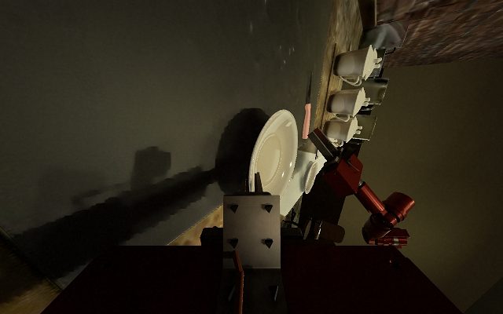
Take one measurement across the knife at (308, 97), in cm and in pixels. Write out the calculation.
Actual span ≈ 17.9 cm
Opposite edges: (305, 138), (311, 72)
Span in the image = √((311 - 305)² + (138 - 72)²) = 66 px
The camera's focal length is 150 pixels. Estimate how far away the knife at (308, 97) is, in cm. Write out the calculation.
Distance = focal length · actual span / span in the image = 150 · 17.9 / 66 = 40.7 cm
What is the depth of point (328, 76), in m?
0.55
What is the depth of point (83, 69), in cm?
9.3
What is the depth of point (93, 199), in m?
0.11
